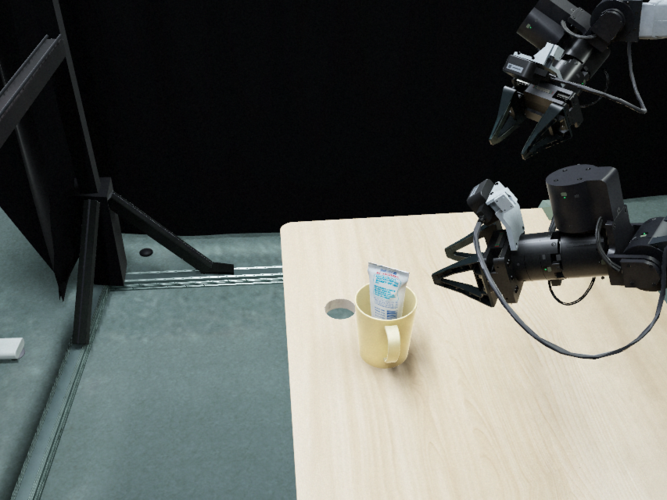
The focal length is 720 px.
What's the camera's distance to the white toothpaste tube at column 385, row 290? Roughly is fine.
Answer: 1.0 m
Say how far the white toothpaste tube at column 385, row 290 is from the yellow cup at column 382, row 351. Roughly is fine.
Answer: 0.1 m
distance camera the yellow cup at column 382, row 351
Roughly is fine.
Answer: 1.0 m
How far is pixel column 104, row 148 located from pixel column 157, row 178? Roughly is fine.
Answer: 0.2 m
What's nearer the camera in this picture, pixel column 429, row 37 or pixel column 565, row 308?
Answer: Pixel column 565, row 308
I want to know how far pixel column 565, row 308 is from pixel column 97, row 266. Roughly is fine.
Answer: 1.5 m
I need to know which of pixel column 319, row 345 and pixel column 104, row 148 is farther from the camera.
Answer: Pixel column 104, row 148
